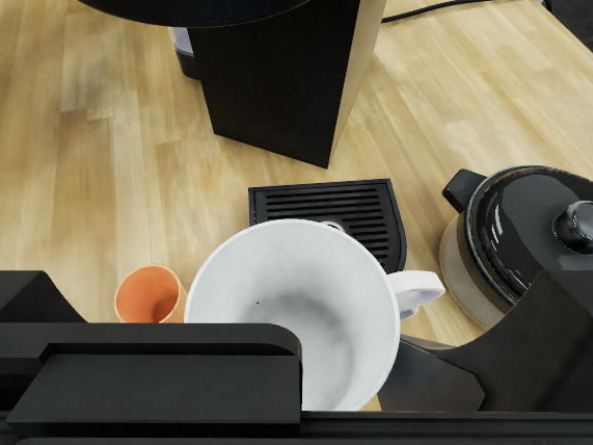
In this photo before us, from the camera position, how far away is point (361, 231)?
263 mm

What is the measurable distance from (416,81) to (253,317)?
1.103 feet

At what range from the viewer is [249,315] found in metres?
0.180

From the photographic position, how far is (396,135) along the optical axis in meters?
0.349

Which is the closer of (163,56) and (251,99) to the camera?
(251,99)

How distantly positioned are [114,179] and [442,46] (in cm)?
40.7

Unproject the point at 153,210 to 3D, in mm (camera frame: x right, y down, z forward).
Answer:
(-128, -11, 298)

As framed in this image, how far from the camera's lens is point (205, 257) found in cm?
28.0

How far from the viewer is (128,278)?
0.710 feet

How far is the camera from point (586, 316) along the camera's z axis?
0.046 m

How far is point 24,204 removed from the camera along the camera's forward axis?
297 millimetres

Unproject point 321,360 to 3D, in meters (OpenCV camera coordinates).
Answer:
(0.012, 0.069, 0.171)

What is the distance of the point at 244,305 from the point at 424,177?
0.756 ft

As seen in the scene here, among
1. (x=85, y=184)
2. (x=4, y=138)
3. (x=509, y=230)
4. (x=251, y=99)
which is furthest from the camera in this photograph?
(x=4, y=138)

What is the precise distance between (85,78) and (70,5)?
151mm

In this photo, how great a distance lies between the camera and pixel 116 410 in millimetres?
34

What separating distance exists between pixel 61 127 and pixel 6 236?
0.404 feet

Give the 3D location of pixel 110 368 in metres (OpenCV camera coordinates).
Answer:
(-0.021, 0.016, 0.038)

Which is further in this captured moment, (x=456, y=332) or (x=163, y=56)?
(x=163, y=56)

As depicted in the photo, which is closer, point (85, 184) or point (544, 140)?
point (85, 184)

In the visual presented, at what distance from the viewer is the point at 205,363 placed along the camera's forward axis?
0.126 ft

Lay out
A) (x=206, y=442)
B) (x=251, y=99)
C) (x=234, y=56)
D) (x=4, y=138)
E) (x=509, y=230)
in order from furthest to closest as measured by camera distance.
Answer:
(x=4, y=138), (x=251, y=99), (x=234, y=56), (x=509, y=230), (x=206, y=442)

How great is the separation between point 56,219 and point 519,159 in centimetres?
43.8
